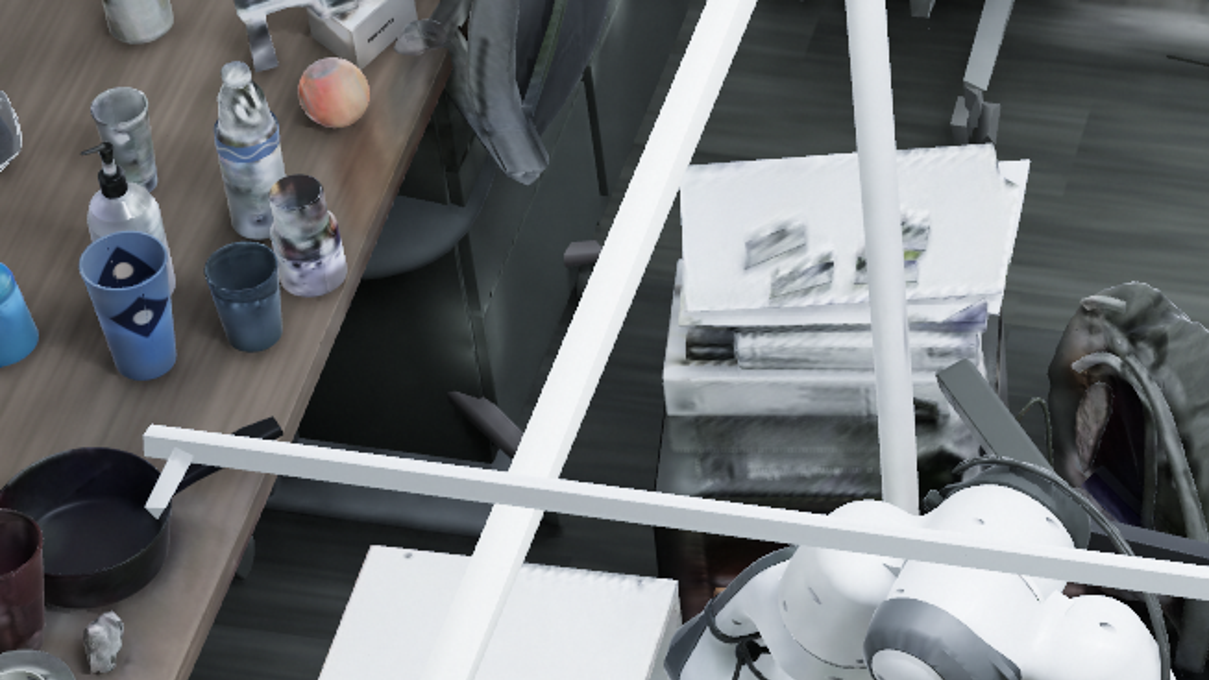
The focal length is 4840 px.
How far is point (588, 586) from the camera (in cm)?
450.0
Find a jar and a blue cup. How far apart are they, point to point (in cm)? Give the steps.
Jar: at (302, 206), depth ≈ 479.9 cm
Blue cup: at (146, 340), depth ≈ 475.5 cm
Difference across the image ≈ 19.9 cm
Depth difference = 479.9 - 475.5 = 4.4 cm
Straight-line distance = √(difference across the image² + depth difference²) = √(19.9² + 4.4²) = 20.4 cm
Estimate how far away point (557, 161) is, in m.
5.802
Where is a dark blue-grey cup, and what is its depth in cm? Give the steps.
Pixel: (254, 294)
Edge pixels: (233, 243), (267, 348)
Size in the image = √((267 - 233)² + (348 - 243)²) = 110 px
Physical size ≈ 10.9 cm
Depth = focal length · physical size / size in the image = 4840 · 10.9 / 110 = 479.6 cm
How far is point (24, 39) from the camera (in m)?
5.156
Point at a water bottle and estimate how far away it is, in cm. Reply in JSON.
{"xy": [246, 193], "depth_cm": 489.0}
